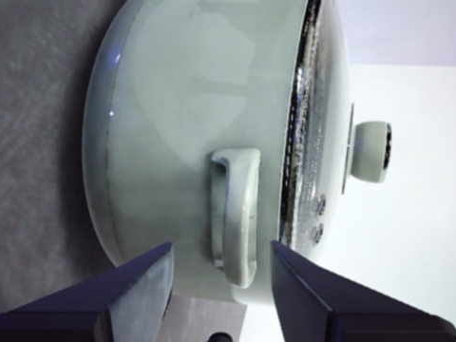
how to center the jaws on the clear glass lid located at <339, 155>? left or right, up or down, how much
A rough figure will do. Say it as you would aloud. right seven centimetres, up one centimetre
Looking at the image, is pixel <314, 43> situated on the gripper's left or right? right
In image space from the wrist cam, does the gripper go up or down toward pixel <223, 99>? up
How far ahead of your fingertips is the clear glass lid, counting only the way the gripper faces? A rough figure will do. Say it as you would aloud. nine centimetres
